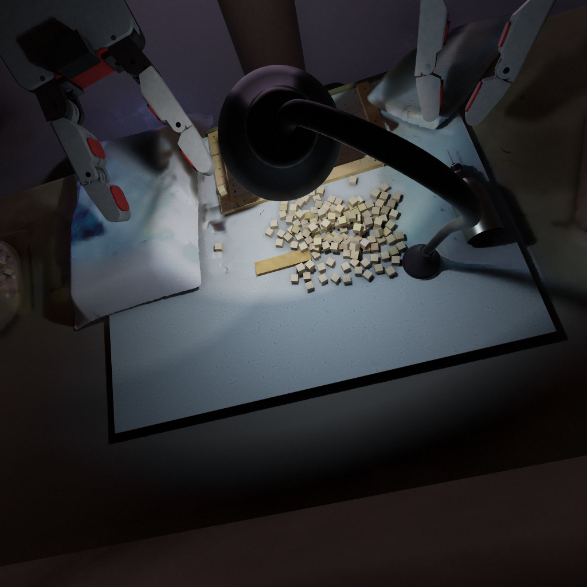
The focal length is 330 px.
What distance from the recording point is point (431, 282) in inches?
17.00

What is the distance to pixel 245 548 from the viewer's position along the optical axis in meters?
0.725

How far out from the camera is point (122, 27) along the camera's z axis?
0.358 metres

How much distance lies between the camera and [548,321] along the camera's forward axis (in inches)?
15.54

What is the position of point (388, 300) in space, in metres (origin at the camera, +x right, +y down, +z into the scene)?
(0.124, 0.009, 0.436)

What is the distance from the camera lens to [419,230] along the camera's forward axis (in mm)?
453

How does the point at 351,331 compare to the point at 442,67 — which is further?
the point at 442,67

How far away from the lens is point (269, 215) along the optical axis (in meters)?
0.503

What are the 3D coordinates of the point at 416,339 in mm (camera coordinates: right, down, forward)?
(154, 58, 417)

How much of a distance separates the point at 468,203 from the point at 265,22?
750 millimetres

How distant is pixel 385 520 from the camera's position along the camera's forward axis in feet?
2.302

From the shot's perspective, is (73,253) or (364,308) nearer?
(364,308)

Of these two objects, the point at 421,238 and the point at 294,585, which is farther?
the point at 294,585

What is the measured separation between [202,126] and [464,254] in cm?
46.4

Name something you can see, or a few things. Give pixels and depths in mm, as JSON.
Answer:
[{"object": "slat", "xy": [270, 265], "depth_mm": 471}]

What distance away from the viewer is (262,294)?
1.543ft

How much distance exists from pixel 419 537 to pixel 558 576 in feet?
0.730

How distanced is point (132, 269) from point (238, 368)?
203 millimetres
